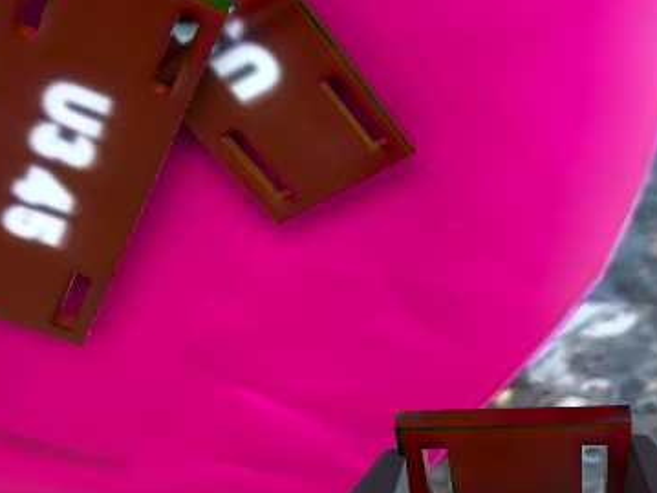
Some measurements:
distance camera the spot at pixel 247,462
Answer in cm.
around 19.8 cm
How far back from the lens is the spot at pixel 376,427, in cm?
around 18.6 cm
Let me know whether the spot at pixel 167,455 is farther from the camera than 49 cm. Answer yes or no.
no
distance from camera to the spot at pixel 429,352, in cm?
around 17.0 cm
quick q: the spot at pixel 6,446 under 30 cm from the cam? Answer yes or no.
yes
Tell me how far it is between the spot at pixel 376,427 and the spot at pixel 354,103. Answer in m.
around 0.079 m
